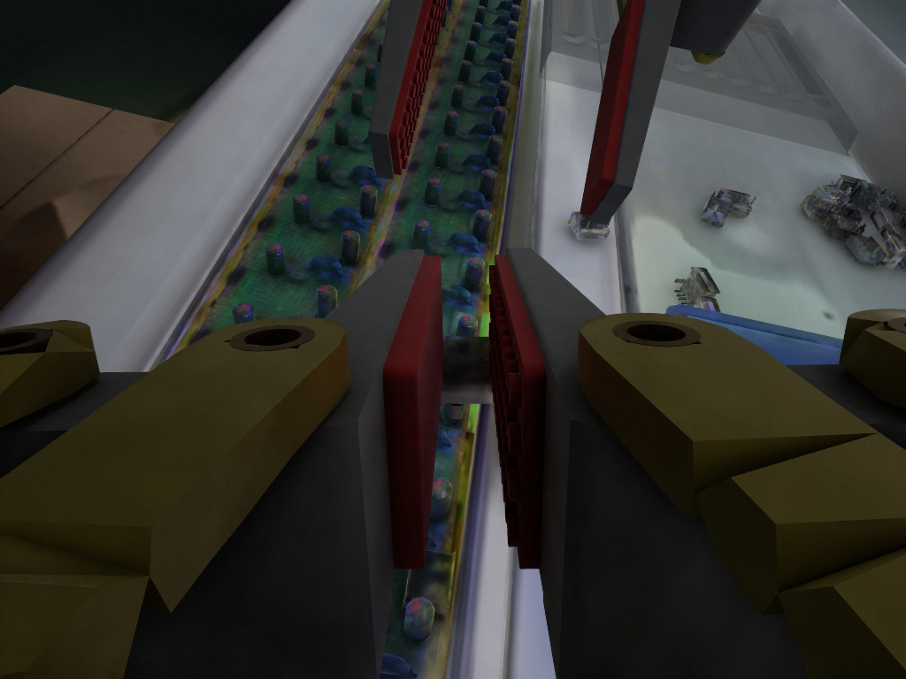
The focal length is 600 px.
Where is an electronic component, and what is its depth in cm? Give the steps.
Pixel: (868, 254)
Endpoints: (852, 235), (877, 265)
Span in pixels = sqrt((877 - 852)**2 + (265 - 235)**2) = 39 px
True span ~ 1.7 cm
Distance = focal length * true span / span in pixels = 600 * 1.7 / 39 = 26.2 cm
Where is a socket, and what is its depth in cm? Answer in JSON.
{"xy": [702, 284], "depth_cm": 22.7}
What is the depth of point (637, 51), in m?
0.150
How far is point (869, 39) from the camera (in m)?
0.366
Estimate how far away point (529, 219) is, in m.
0.254
